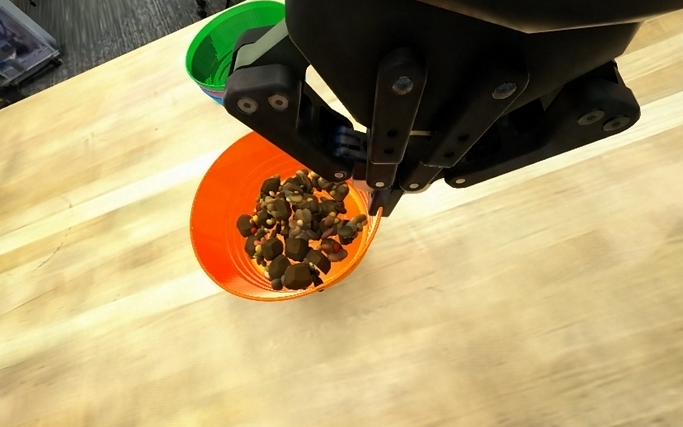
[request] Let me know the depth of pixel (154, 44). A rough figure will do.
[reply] 0.42m
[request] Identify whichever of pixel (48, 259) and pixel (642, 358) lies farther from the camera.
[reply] Pixel (48, 259)
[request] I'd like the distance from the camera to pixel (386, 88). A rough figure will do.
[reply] 0.07m
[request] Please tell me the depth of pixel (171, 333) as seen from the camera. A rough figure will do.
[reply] 0.24m
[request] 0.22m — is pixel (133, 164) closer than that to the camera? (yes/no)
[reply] No
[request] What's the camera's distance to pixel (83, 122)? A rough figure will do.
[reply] 0.38m
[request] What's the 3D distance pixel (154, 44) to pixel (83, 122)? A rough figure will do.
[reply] 0.15m
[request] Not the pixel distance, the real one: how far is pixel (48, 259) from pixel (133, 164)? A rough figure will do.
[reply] 0.13m
